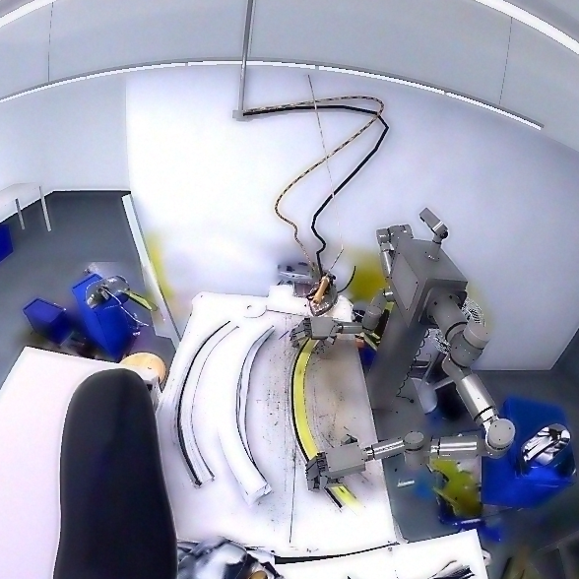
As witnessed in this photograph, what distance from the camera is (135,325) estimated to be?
2492 millimetres

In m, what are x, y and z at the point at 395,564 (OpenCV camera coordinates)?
(0.310, 0.837, 0.658)

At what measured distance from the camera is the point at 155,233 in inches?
74.92

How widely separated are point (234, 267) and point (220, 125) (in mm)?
883

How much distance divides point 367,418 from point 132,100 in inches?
78.46

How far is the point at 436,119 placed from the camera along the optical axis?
1.360 m

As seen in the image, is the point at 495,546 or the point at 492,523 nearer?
the point at 495,546

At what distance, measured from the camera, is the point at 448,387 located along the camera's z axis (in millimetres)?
2197

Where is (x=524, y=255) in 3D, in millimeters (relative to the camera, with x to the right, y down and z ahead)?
(1600, -222, 1724)

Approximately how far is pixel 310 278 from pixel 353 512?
1.419 m

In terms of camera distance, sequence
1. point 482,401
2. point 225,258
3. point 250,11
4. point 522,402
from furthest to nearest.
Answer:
point 225,258
point 522,402
point 250,11
point 482,401

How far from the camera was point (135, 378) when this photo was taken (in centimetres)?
92.5

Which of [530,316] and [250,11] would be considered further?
[530,316]

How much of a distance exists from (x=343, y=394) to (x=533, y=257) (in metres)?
1.692

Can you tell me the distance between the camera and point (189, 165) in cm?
163.7

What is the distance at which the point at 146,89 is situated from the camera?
4.542 ft

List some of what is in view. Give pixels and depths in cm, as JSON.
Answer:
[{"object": "yellow curved strip", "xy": [299, 416], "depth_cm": 109.1}, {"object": "curved navy-edged white strip", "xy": [292, 394], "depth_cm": 117.4}, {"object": "silver iron", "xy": [324, 299], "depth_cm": 158.8}]

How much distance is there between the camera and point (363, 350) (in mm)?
1777
